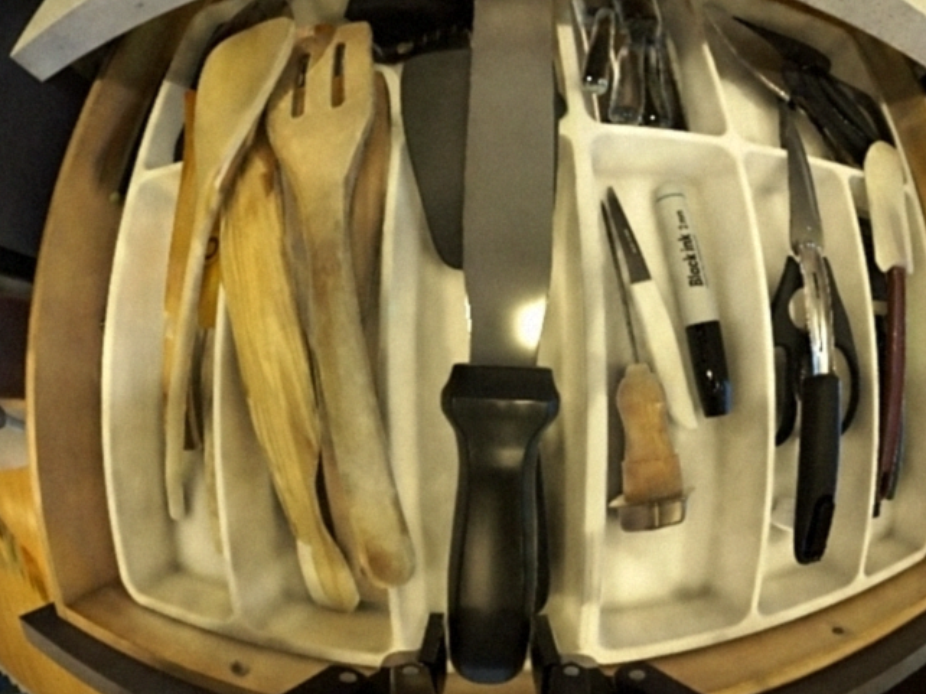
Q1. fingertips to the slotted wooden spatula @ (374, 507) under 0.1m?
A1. yes

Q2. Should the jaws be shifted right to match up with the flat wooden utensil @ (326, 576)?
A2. no

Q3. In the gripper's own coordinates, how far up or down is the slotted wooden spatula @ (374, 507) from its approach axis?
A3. up by 5.0cm

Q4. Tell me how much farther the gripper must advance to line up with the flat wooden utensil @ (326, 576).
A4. ~6.1cm

